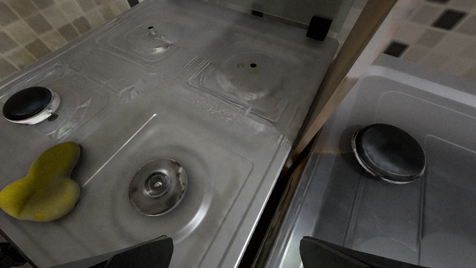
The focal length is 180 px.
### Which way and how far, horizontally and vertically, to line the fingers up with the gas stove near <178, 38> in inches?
5.3 in left / 6.3 in up

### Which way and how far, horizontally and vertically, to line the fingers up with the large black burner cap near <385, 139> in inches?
8.0 in right / 0.1 in up

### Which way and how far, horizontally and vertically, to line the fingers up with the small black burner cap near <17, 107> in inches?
12.8 in left / 1.5 in up

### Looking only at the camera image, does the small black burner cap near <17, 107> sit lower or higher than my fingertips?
higher

